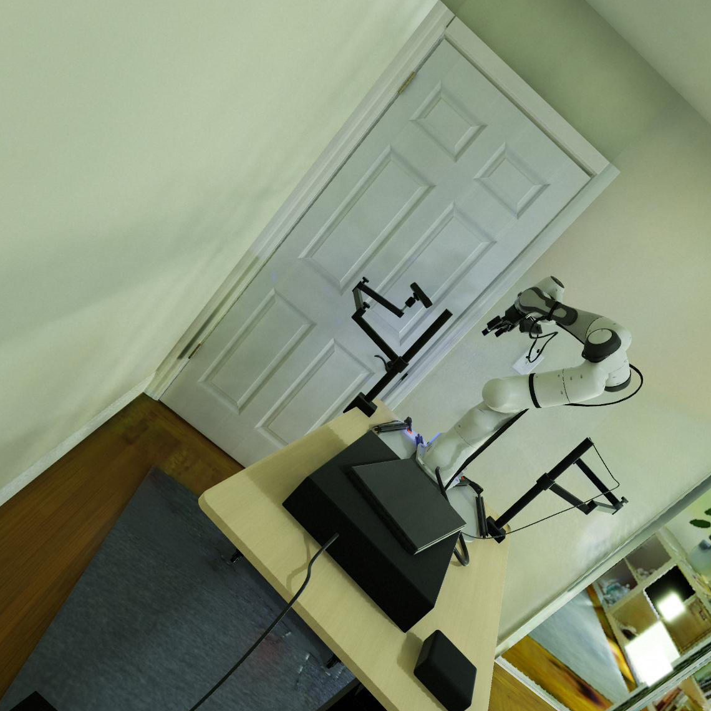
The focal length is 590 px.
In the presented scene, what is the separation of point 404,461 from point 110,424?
148.7 cm

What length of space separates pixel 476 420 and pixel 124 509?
132.6 cm

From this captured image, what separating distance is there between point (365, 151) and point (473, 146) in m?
0.43

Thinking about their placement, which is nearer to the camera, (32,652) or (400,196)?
(32,652)

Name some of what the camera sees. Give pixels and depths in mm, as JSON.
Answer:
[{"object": "black rectangular slab", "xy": [418, 502], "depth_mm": 1417}]

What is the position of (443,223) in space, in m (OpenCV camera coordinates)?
(0.370, -0.557, 2.511)

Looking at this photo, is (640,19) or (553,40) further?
(553,40)

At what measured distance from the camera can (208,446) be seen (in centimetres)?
285.8

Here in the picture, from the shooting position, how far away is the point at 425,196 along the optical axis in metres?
2.48

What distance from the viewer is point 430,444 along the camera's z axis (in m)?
2.00

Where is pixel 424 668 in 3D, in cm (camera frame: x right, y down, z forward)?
(12.6, 57.1, 106.9)

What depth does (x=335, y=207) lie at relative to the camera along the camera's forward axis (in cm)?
252.6

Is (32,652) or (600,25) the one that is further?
(600,25)

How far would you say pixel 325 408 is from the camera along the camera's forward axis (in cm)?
279.2

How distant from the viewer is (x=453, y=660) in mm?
1118

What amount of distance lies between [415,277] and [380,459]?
4.047ft

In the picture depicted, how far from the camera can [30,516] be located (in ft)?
6.16

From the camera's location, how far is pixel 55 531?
1.90 meters
